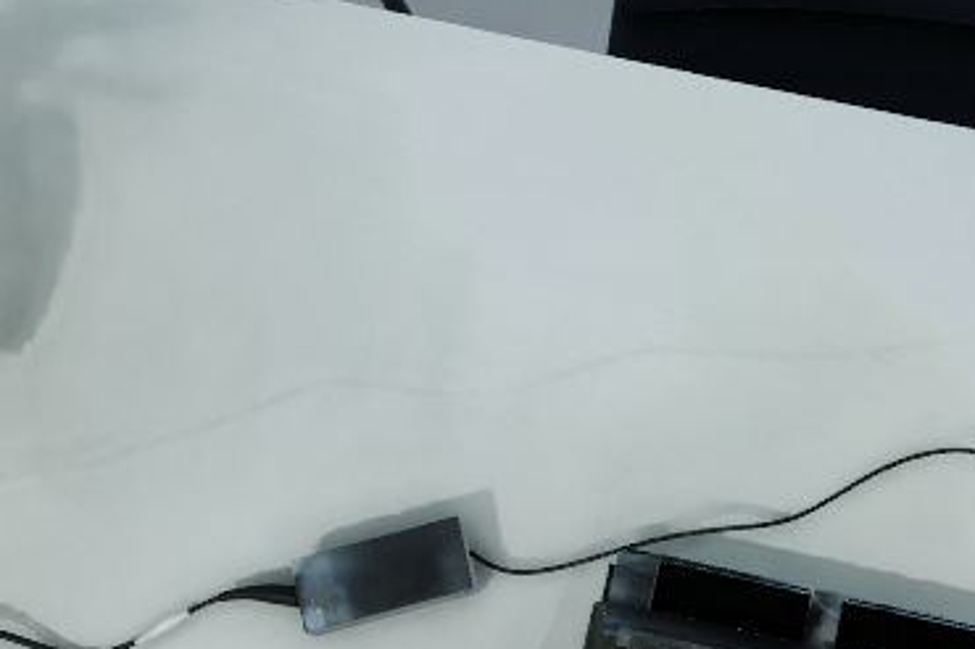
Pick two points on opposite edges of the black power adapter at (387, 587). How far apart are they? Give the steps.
Actual size ≈ 5.0 cm
Endpoints: (374, 538), (395, 616)
Apparent size = √((395 - 374)² + (616 - 538)²) = 81 px
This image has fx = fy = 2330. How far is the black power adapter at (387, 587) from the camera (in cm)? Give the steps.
Depth = focal length × actual size / apparent size = 2330 × 5.0 / 81 = 143.8 cm
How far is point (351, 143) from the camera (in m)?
1.61
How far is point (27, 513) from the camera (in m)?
1.53
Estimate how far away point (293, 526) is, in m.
1.52
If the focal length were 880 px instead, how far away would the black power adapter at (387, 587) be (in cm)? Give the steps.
Depth = focal length × actual size / apparent size = 880 × 5.0 / 81 = 54.3 cm
